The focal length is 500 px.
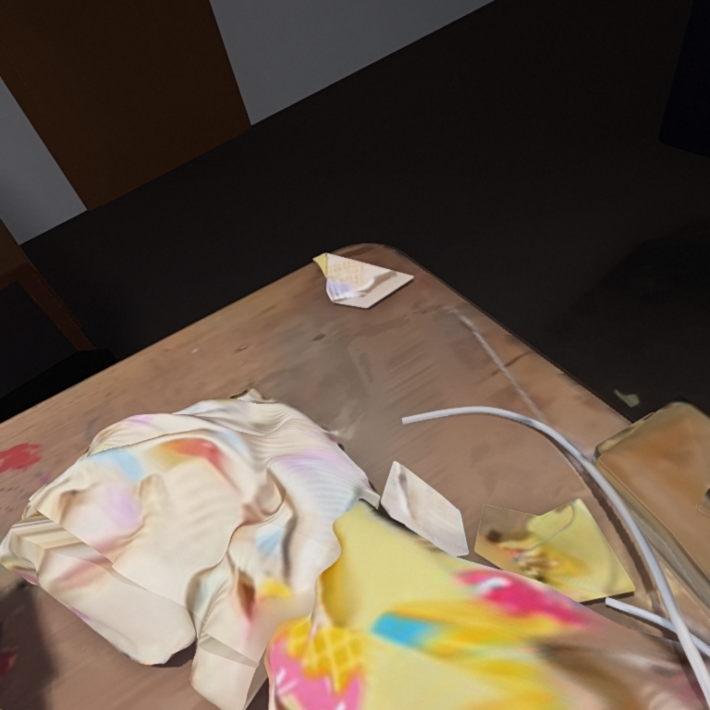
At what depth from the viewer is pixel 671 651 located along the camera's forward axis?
19.6cm

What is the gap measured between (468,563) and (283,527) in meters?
0.08

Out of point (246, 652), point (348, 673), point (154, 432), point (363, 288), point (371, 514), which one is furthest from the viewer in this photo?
point (363, 288)

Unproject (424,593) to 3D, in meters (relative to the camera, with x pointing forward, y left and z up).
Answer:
(0.197, -0.027, -0.094)

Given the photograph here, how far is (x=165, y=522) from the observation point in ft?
0.80

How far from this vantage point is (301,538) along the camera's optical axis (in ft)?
0.73

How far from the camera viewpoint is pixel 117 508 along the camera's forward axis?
0.25m

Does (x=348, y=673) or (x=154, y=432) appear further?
(x=154, y=432)

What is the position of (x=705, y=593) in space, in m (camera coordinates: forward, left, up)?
(0.212, -0.148, -0.101)

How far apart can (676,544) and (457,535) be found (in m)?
0.10

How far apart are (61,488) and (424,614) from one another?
7.21 inches

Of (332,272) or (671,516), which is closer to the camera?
(671,516)

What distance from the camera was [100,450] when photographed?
0.896 feet

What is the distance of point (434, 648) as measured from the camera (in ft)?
0.59

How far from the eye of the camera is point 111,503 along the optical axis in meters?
0.25

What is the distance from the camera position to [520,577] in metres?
0.21

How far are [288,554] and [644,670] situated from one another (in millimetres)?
145
